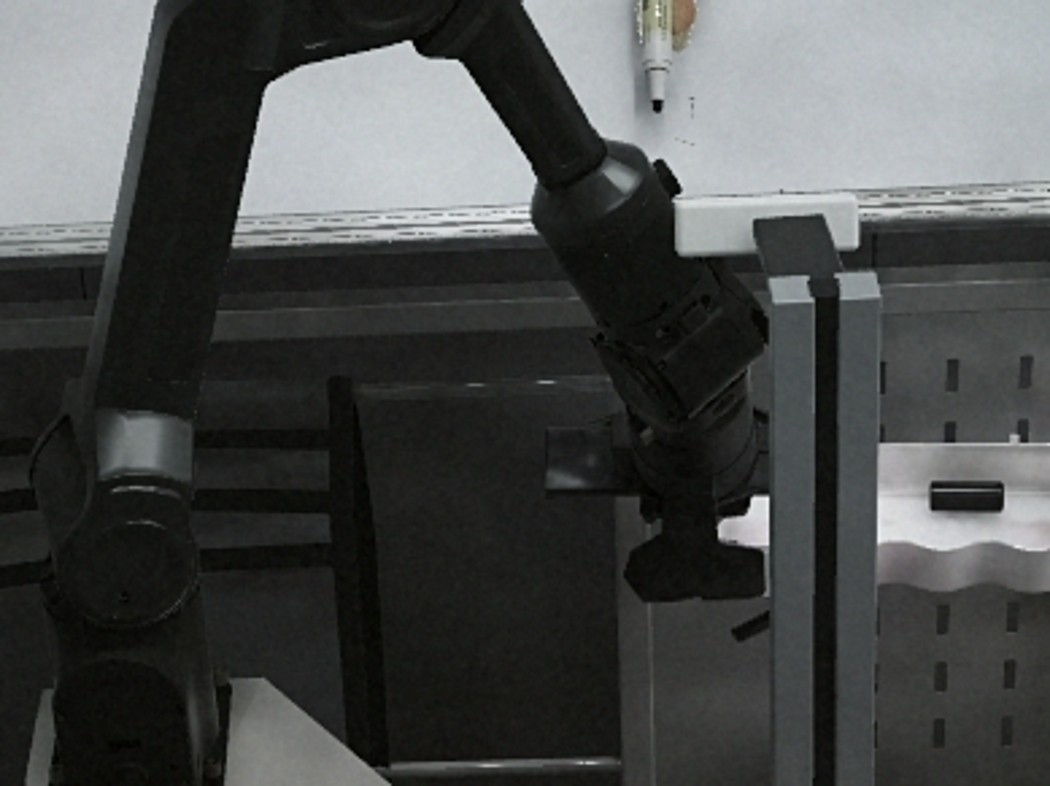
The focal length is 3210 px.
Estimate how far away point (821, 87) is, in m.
1.672
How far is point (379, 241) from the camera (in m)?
1.667
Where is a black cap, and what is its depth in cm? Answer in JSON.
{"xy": [943, 495], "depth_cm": 162.5}
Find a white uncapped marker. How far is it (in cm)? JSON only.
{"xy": [668, 39], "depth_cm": 165.6}
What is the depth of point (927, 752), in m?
1.896
